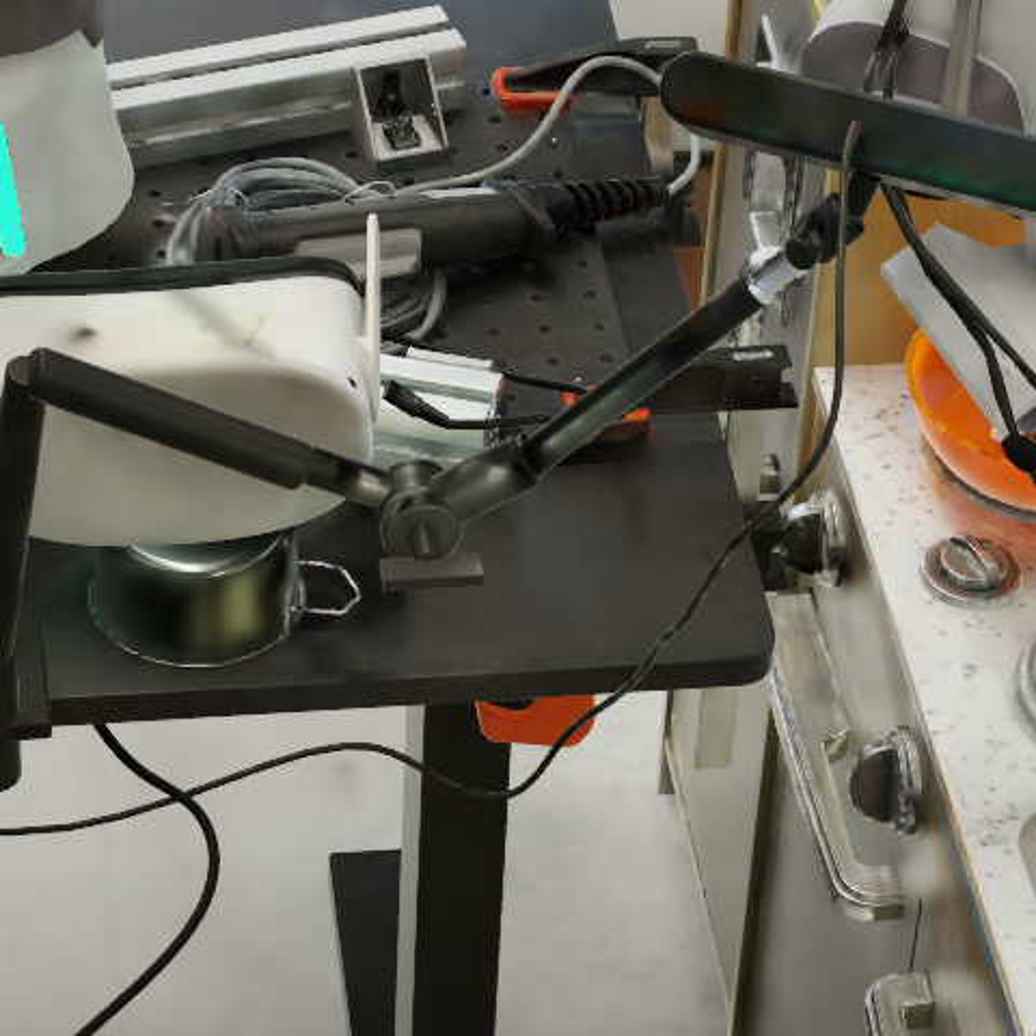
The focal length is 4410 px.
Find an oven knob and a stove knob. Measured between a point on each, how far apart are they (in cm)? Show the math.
Oven knob: at (883, 760), depth ≈ 220.1 cm
Stove knob: at (963, 562), depth ≈ 224.7 cm
Gap in the image plane ≈ 10.7 cm
Depth gap = 224.7 − 220.1 = 4.6 cm
Total distance = √(gap in the image plane² + depth gap²) = √(10.7² + 4.6²) = 11.6 cm
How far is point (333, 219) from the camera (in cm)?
205.3
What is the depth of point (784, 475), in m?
2.475
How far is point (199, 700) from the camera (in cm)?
190.1
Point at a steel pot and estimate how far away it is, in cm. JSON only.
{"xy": [145, 603], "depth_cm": 189.2}
